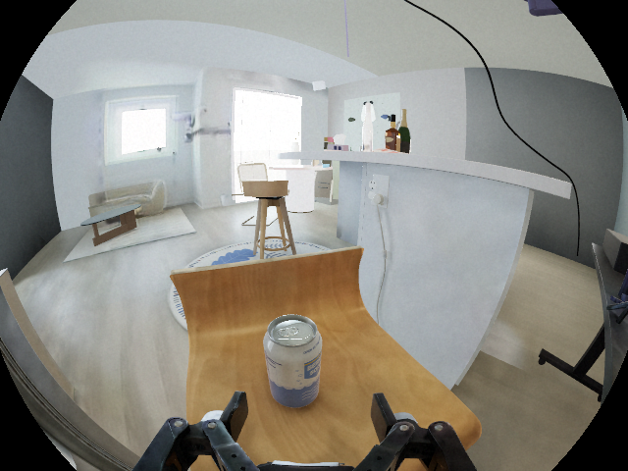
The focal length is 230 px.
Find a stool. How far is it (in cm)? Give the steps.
Location: (270, 191)
Edge pixels: (264, 180), (272, 251)
Apparent span = √((272 − 264)² + (251 − 180)²) = 71 px
Physical span ≈ 56.4 cm
Distance = focal length × physical span / apparent span = 230 × 56.4 / 71 = 182.7 cm
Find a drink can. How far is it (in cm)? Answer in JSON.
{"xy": [301, 363], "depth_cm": 21.0}
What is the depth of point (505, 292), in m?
0.514
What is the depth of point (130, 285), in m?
1.428
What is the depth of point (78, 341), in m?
0.747
